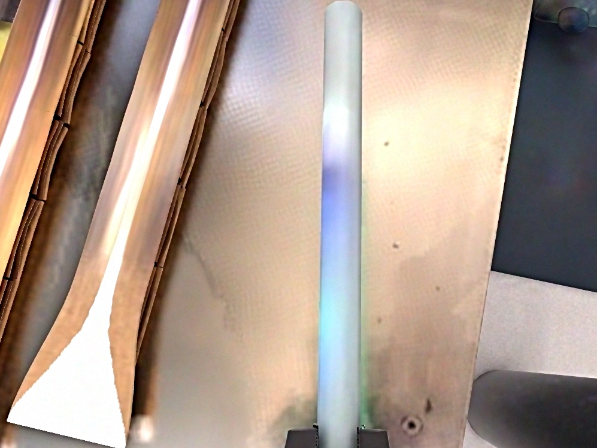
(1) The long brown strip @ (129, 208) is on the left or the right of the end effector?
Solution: It's left for the long brown strip @ (129, 208).
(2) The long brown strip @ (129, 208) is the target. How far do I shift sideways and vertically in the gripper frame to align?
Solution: You'd move 9.4 centimetres to the left and 5.0 centimetres up.
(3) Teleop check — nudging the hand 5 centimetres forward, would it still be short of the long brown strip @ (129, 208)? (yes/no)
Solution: Yes
